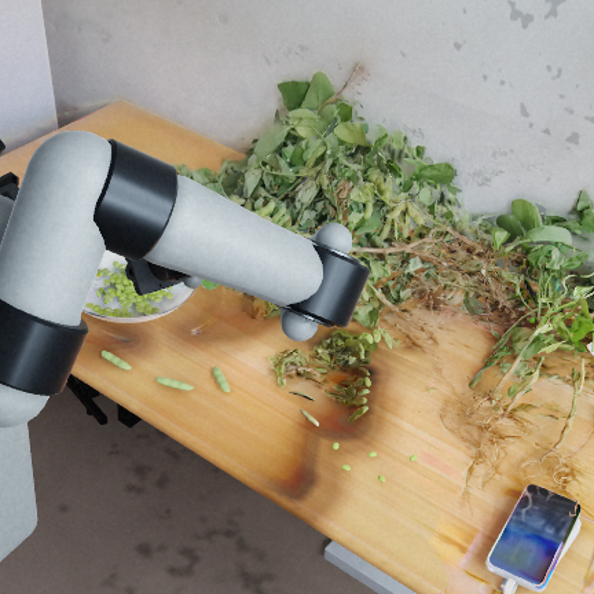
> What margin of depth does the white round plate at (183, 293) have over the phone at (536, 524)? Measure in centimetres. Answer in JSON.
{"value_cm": 32}
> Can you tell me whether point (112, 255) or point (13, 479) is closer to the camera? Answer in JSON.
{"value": "point (13, 479)"}
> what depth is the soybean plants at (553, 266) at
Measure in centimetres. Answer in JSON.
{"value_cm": 152}
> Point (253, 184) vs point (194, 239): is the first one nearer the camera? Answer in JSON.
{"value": false}
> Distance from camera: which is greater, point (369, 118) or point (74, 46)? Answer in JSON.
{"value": "point (74, 46)"}
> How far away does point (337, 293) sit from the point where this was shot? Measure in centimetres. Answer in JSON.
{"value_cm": 102}
